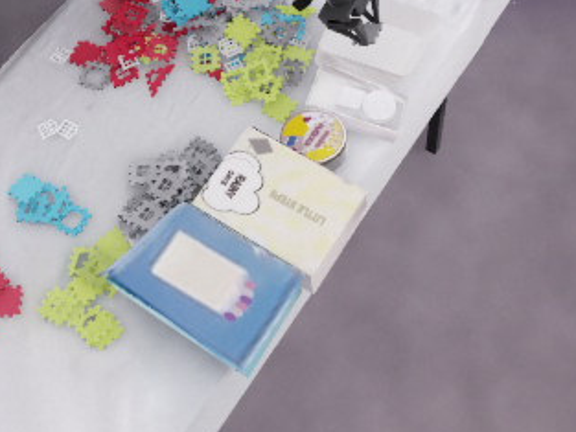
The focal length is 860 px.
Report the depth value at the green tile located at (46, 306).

1.41 m

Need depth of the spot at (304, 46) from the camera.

1.56 m

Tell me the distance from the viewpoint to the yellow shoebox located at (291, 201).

1.35 m

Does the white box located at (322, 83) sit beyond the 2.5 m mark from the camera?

No

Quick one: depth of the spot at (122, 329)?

1.39 m

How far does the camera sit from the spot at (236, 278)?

1.30 m

